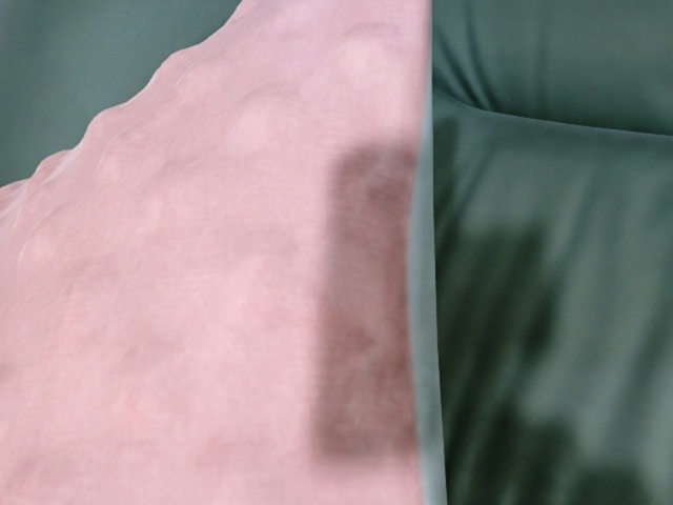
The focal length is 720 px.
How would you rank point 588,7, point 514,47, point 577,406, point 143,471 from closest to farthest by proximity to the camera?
point 143,471, point 577,406, point 588,7, point 514,47

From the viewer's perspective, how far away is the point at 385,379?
0.307 feet

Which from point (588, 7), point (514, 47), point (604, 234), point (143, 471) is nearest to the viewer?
point (143, 471)

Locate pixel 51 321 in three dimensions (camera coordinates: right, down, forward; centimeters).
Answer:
(-4.2, 1.0, 10.5)

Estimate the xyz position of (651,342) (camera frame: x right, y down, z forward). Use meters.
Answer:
(0.100, 0.029, 0.227)

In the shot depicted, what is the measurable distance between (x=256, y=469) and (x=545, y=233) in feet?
0.71

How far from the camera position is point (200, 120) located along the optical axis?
117mm

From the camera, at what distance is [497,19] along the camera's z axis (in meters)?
0.33

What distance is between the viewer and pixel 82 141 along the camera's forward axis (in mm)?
156

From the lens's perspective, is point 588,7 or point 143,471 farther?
point 588,7

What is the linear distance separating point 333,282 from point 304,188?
0.01 metres

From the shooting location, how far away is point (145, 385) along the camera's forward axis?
0.09 m

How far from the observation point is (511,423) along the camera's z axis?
25.0 centimetres

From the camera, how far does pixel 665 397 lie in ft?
0.71

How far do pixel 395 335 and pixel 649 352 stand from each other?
6.22 inches

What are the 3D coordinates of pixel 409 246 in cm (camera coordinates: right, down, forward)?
(1.1, -0.1, 10.7)

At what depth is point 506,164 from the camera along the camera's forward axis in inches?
12.24

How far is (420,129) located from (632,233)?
16.5 cm

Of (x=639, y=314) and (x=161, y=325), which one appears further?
(x=639, y=314)

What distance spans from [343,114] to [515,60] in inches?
9.41

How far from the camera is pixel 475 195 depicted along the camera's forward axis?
12.19 inches

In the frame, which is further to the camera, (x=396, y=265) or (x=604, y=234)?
(x=604, y=234)

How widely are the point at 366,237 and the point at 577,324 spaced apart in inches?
6.55
